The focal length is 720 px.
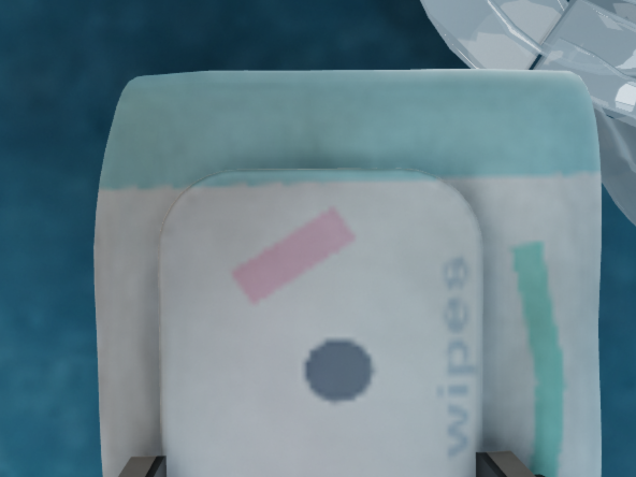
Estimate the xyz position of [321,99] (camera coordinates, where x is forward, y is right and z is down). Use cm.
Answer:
(14.7, 0.1, -2.9)

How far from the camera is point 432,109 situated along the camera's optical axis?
0.15m

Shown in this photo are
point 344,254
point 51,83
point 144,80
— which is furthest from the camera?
point 51,83

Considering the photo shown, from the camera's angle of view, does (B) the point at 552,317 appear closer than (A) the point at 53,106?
Yes

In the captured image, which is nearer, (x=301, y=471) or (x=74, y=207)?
(x=301, y=471)

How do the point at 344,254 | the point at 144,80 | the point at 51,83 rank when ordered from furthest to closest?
the point at 51,83, the point at 144,80, the point at 344,254

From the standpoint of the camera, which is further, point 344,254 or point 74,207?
point 74,207

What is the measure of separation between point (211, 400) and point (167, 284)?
2.5cm

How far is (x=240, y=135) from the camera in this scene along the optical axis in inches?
5.69

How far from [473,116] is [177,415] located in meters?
0.08

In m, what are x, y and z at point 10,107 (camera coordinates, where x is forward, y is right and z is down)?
(0.237, -0.102, -0.043)

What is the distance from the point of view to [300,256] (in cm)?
14.1

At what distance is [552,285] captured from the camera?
0.478 ft

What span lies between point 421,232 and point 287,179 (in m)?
0.03

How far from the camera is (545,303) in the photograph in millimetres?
146

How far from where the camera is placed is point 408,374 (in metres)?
0.14

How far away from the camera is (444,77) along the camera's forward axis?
0.499 ft

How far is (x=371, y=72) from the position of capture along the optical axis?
6.09 inches

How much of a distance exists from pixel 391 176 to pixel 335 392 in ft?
0.14

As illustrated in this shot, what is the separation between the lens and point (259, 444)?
5.65 inches

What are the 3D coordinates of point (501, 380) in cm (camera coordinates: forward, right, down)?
(14.5, 3.7, 2.8)

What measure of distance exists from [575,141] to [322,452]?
0.265ft

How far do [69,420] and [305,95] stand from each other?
6.13 inches
